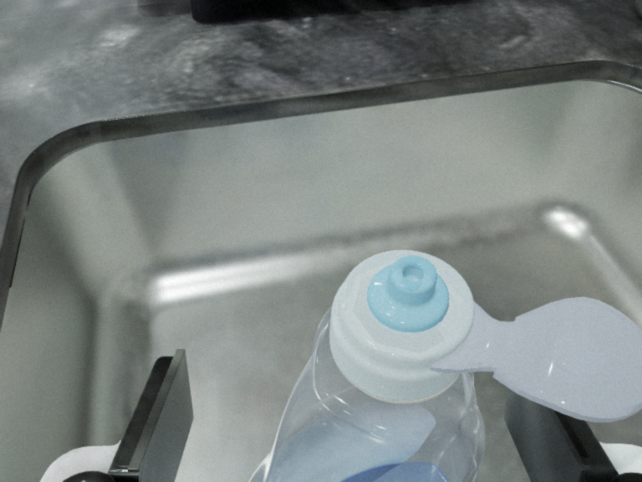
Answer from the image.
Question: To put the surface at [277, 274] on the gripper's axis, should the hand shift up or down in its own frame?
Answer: You'd move down.

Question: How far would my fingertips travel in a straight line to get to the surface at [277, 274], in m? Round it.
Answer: It measures 0.27 m.

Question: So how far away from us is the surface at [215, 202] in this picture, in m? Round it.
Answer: Its depth is about 0.37 m.

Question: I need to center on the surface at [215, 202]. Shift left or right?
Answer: Easy: left.

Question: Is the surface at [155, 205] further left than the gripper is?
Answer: Yes

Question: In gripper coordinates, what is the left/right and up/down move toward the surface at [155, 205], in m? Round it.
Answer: Move the gripper 0.12 m left and 0.04 m down.

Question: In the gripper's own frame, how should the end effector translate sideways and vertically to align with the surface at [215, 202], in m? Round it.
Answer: It's 0.08 m left and 0.04 m down.

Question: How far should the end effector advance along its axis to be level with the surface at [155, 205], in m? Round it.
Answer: 0.22 m ahead.

